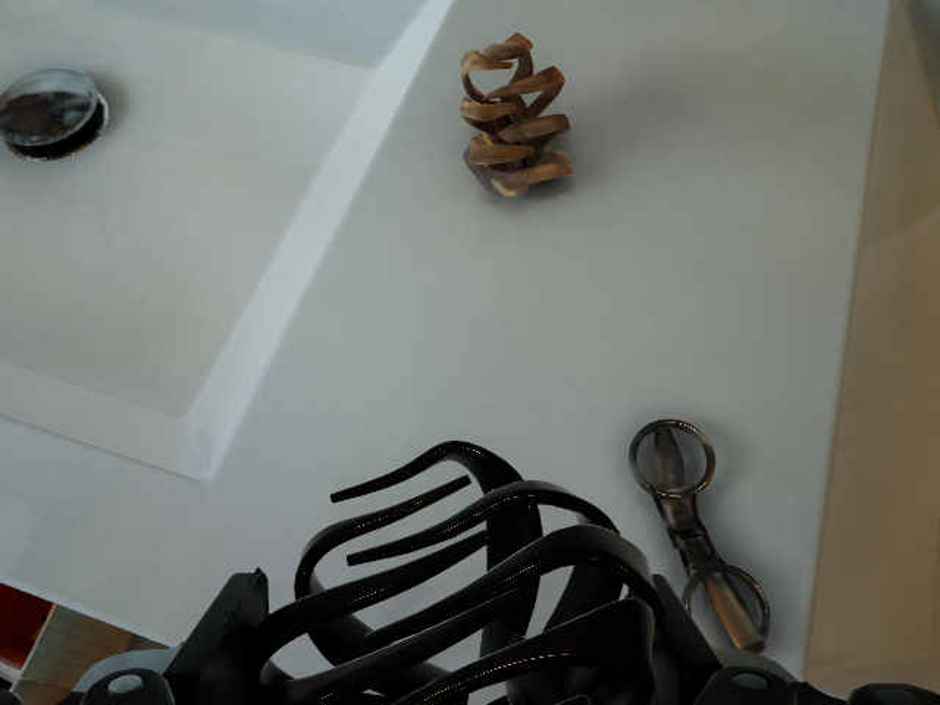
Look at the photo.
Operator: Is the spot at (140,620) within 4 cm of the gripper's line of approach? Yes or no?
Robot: no
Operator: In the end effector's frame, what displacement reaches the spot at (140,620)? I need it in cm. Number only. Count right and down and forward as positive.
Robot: -9.7, +4.0, +7.5
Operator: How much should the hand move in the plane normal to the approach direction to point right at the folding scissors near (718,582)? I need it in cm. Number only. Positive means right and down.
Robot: +7.9, +2.4
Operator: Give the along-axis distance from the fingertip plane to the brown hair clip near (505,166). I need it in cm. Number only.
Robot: 16.0
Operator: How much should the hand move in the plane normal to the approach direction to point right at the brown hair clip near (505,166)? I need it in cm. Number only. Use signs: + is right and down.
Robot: +1.8, -10.7
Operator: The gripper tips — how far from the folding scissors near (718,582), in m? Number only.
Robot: 0.107
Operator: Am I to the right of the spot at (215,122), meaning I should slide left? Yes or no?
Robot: yes
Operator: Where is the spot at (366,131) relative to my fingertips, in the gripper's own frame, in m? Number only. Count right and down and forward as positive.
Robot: -0.048, -0.134, +0.251
